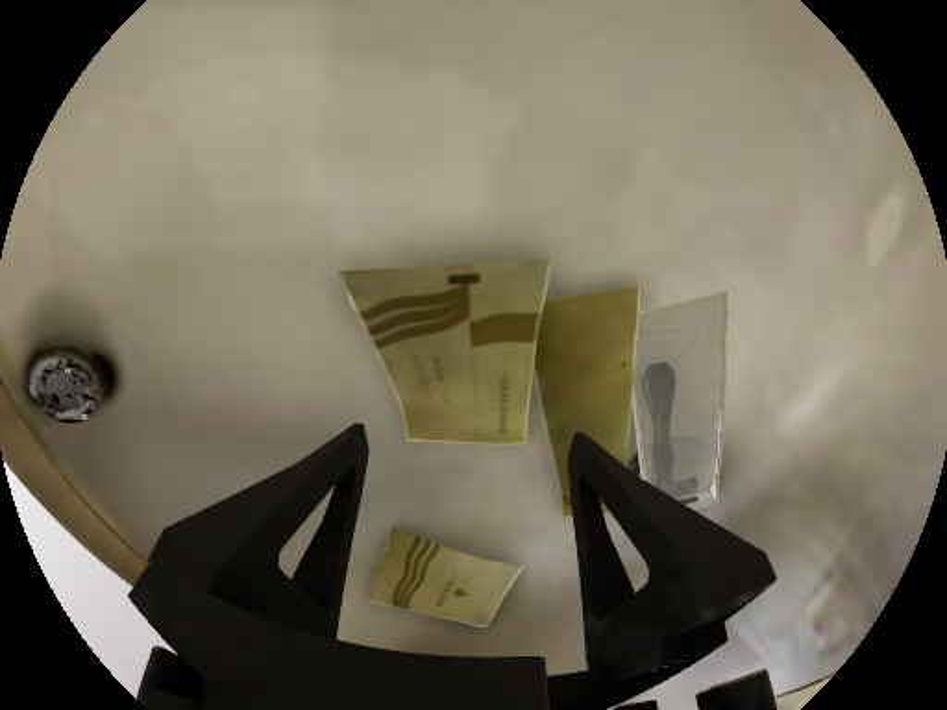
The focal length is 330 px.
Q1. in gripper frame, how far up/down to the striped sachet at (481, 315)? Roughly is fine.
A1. Up by 0.04m.

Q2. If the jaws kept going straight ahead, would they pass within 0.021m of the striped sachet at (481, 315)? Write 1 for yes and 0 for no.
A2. 0

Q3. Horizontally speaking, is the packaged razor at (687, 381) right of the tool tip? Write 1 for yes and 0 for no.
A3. 1

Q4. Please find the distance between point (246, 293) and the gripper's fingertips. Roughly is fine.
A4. About 0.09m.

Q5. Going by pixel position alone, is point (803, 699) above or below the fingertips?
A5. Below.

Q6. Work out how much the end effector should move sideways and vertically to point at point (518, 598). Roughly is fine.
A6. Right by 0.04m, down by 0.19m.

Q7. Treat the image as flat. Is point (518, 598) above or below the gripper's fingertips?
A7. Below.

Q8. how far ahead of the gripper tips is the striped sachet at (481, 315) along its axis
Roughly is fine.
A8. About 0.02m.

